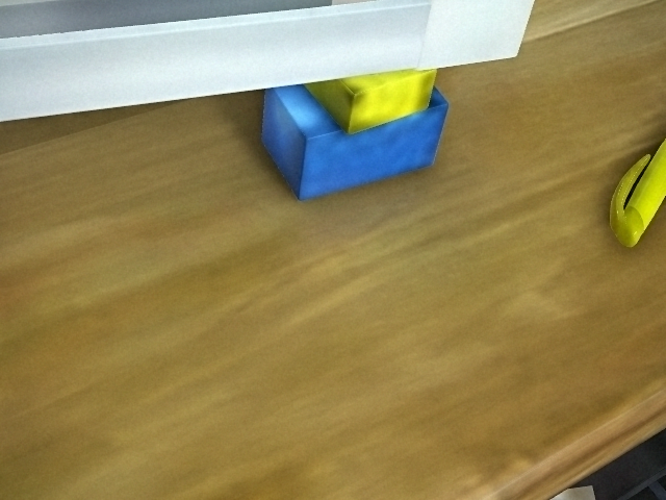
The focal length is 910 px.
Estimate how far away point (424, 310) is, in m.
0.317
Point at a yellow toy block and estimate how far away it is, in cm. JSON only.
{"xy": [384, 109], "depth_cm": 32.3}
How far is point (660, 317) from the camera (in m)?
0.327
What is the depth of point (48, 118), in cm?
35.9
